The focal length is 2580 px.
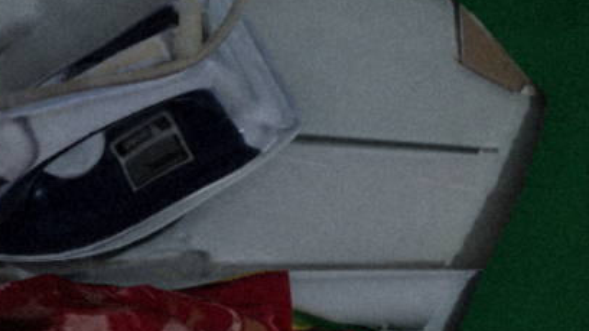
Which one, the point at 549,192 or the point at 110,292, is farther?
the point at 549,192

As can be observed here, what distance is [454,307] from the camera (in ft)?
4.88

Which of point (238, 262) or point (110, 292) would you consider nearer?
point (110, 292)

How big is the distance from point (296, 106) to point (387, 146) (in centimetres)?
8.1

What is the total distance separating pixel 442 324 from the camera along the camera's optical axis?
4.885 ft

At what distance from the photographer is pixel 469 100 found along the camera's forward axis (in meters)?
1.54

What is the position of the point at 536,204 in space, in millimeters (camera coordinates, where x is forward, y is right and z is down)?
(1491, 140, 22)

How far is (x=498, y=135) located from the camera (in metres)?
1.54

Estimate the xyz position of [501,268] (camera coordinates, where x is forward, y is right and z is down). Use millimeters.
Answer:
(1477, 118, 59)

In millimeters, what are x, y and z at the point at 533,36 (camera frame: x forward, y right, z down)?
(1546, 143, -77)

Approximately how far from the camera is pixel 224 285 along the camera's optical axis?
1411 millimetres

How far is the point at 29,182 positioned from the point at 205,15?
0.442ft

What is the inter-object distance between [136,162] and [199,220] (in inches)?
3.17

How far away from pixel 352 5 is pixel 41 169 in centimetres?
24.7

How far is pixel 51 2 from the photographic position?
1.56 meters

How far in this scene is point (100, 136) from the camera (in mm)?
1460

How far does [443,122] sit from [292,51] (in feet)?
0.33

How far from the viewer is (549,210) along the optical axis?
149.0 cm

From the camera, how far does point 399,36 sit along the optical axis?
1.56 meters
